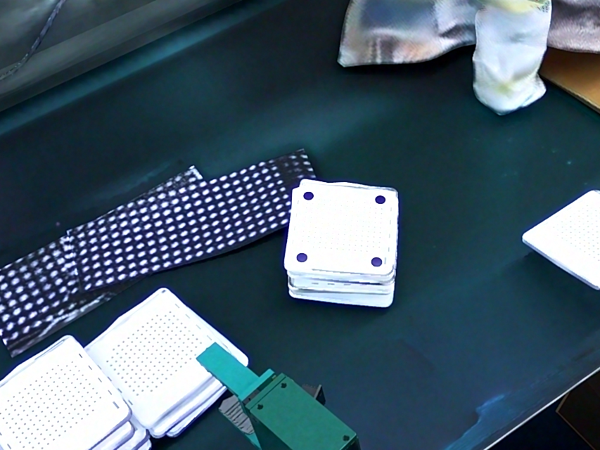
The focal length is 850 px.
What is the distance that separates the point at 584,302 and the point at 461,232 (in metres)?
0.163

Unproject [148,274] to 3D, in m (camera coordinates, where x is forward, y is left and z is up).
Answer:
(1.006, 0.179, -0.059)

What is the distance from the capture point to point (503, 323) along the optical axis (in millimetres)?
962

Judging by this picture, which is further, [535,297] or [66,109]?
[66,109]

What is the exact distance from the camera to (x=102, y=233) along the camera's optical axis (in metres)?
1.037

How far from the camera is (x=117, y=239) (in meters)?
1.032

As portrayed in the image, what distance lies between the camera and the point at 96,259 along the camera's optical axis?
3.331 feet

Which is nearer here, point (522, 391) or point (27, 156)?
point (522, 391)

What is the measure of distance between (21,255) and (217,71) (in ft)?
1.241

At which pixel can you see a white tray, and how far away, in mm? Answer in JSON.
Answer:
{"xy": [582, 253], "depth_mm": 918}

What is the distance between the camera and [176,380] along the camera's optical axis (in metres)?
0.865

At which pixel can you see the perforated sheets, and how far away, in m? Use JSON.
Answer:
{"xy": [60, 274], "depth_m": 1.008}

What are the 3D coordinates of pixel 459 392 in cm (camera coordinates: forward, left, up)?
(91.5, -17.1, -17.9)

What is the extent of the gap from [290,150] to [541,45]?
340 millimetres

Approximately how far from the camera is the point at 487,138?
3.671ft

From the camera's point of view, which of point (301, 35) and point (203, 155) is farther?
point (301, 35)

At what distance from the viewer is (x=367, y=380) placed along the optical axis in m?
0.925

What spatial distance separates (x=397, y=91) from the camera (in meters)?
1.170

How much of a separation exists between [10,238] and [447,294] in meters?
0.532
